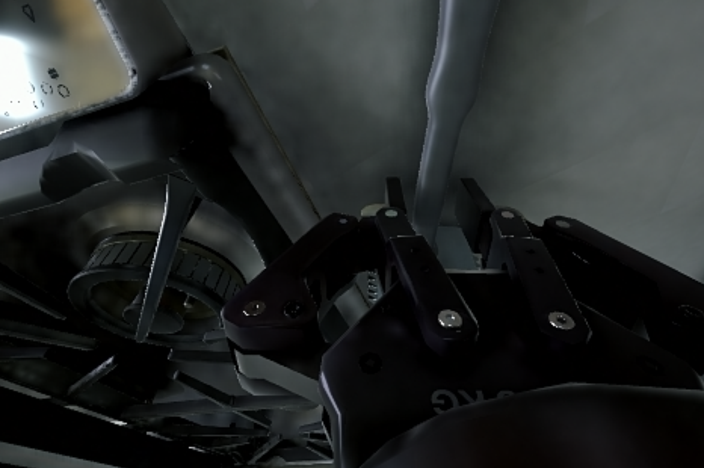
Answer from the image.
The spot at column 80, row 281 sits on which side of the fingers, left or right? Answer in JSON.
Answer:
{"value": "left"}
The spot at column 461, row 172 sits on which side of the fingers, left or right? Answer in JSON.
Answer:
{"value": "right"}
From the tips of the fingers, how far forward along the approach axis is the spot at column 461, row 172? Report lengths in inches. Answer in JSON.
Answer:
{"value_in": 0.2}
What is the distance between the camera and the spot at column 80, row 281? Report lengths in inches. Answer in JSON.
Answer:
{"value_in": 8.6}
